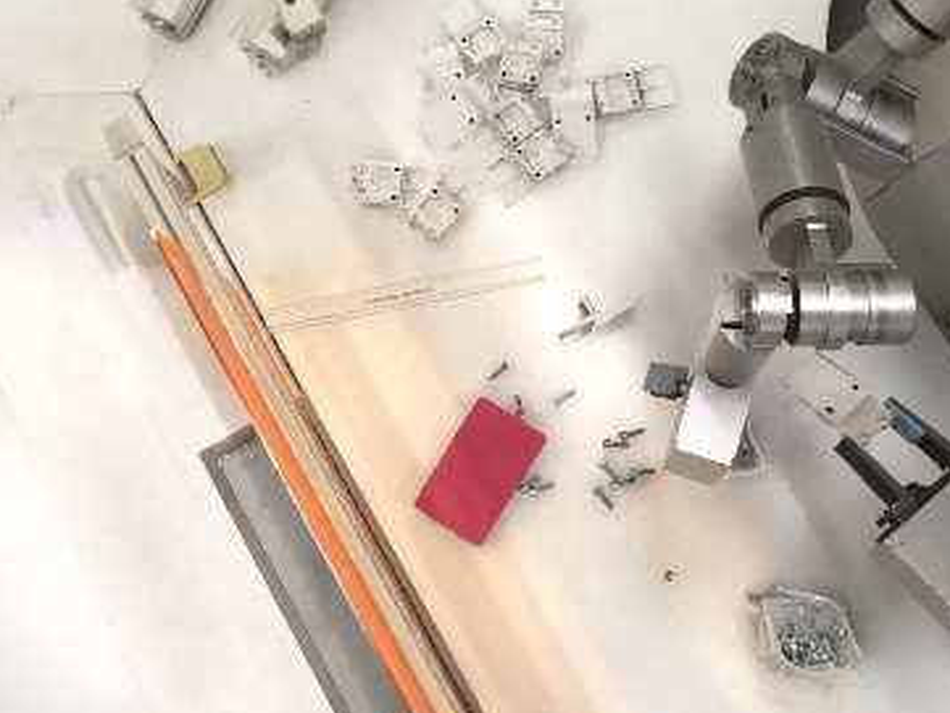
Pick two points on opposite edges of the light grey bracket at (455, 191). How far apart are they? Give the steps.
Actual span ~ 8.4 cm
Edges: (423, 226), (473, 172)
Span in pixels = sqrt((473 - 423)**2 + (226 - 172)**2) = 74 px
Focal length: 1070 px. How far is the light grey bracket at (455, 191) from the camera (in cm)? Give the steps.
Distance from the camera = focal length * actual span / span in pixels = 1070 * 8.4 / 74 = 121.5 cm
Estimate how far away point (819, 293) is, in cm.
69.1
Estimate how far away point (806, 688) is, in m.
1.06
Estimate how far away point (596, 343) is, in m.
1.14
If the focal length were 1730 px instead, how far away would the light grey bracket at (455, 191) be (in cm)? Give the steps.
Distance from the camera = focal length * actual span / span in pixels = 1730 * 8.4 / 74 = 196.4 cm
